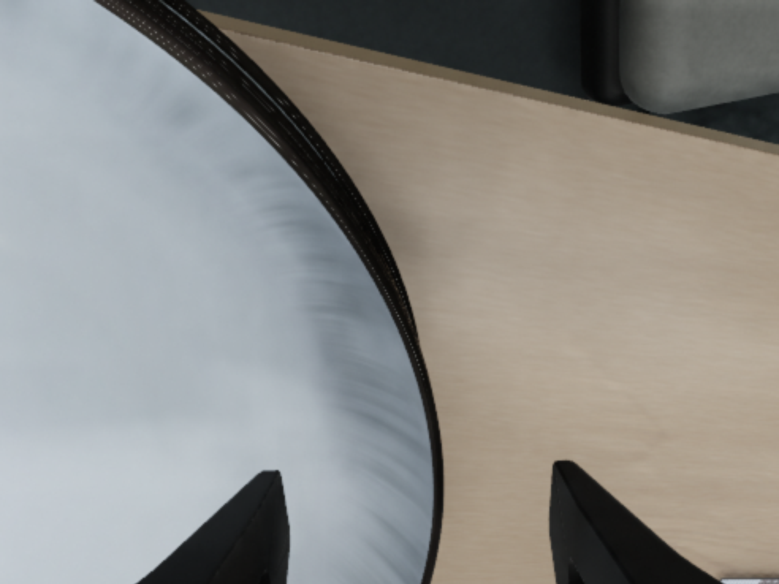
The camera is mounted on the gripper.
Prompt: Under 2 cm from my fingertips to point (x=121, y=304)? (Y/N)
Response: N

Prompt: Align with point (x=129, y=583): left or right?
Response: left

Prompt: How far forward along the tool axis does point (x=129, y=583) sit relative to the gripper's fingertips? Measure in cm. Just the number.
Response: 1.3

Prompt: Please state the horizontal and vertical adjustment that aligns the gripper's axis with point (x=152, y=206). Measure in cm.
Response: 3.8 left and 4.1 up

Prompt: After going 4 cm forward, am I still short of point (x=152, y=206)? (Y/N)
Response: N

